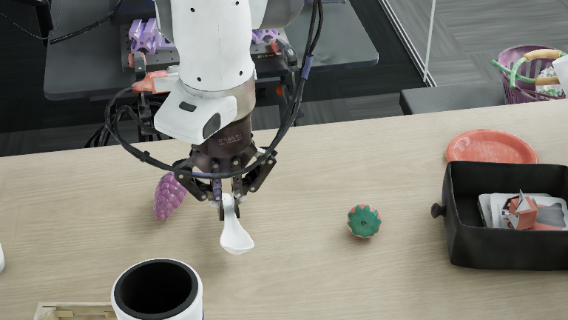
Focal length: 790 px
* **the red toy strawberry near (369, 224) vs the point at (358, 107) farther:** point at (358, 107)
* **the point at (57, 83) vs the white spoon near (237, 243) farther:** point at (57, 83)
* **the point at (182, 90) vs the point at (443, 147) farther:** point at (443, 147)
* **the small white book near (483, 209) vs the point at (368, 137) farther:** point at (368, 137)
